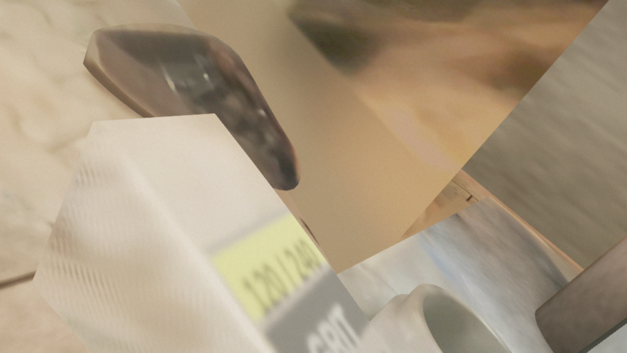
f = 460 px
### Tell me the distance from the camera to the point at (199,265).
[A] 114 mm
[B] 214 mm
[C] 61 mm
A

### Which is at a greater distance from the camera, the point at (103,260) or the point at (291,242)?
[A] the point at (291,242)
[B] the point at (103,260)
A

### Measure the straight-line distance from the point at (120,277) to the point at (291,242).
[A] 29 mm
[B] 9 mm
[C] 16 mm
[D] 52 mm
D

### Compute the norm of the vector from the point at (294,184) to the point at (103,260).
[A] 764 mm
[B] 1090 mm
A

